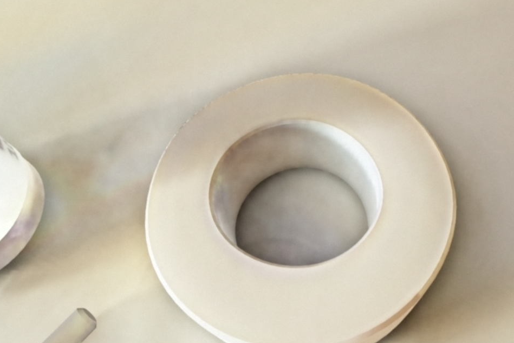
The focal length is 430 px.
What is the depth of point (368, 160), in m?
0.102
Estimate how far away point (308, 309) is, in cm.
8.5
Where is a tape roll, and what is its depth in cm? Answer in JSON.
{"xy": [408, 201], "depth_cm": 9.4}
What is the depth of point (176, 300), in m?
0.091
